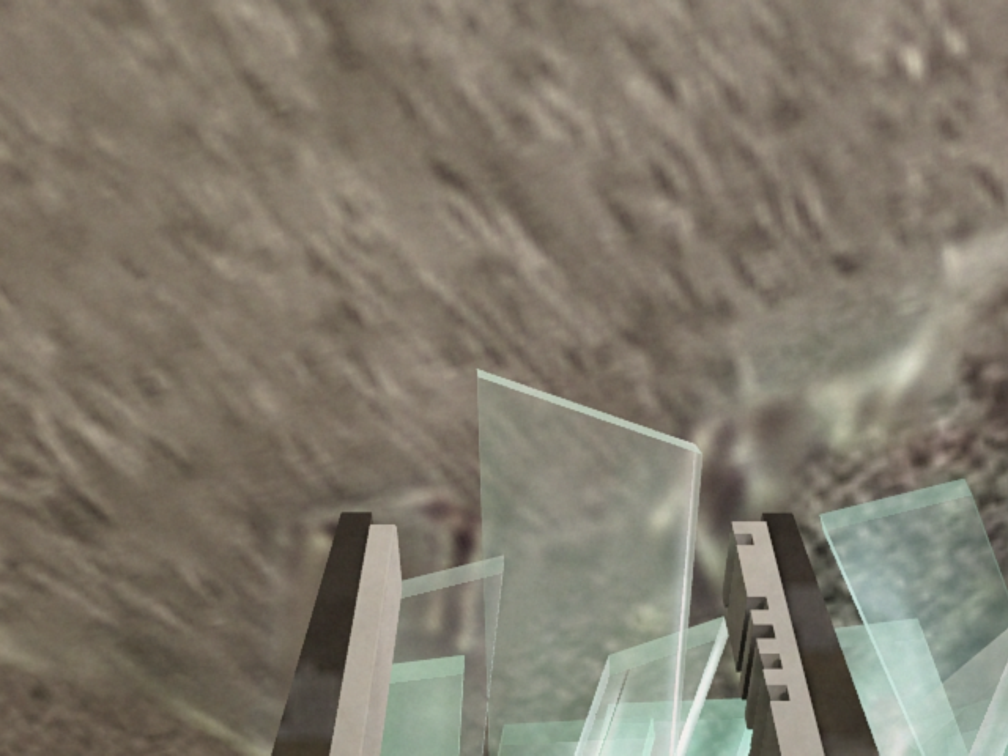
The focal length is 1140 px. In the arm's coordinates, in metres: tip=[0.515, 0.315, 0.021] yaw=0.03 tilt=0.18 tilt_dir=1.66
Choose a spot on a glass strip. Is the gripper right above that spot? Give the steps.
Glass strip: pixel (578, 570)
Going straight down, the gripper lands at: (564, 504)
Offset right in the image ≈ 0.002 m
Offset up in the image ≈ -0.009 m
Image right, in the arm's axes = (cos(yaw), sin(yaw)) = (cos(0.03), sin(0.03)) = (1.000, 0.030)
Image up, in the arm's axes = (-sin(yaw), cos(yaw)) = (-0.030, 1.000)
Move = offset right × image right + offset up × image up = 0.002 × (1.000, 0.030) + (-0.009) × (-0.030, 1.000) = (0.002, -0.009) m
Target = tip + move = (0.515, 0.315) + (0.002, -0.009) = (0.517, 0.306) m
Distance to move = √(0.002² + (-0.009)²) = 0.009 m
Lined up (within 0.02 m)? 0.009 < 0.02, so yes
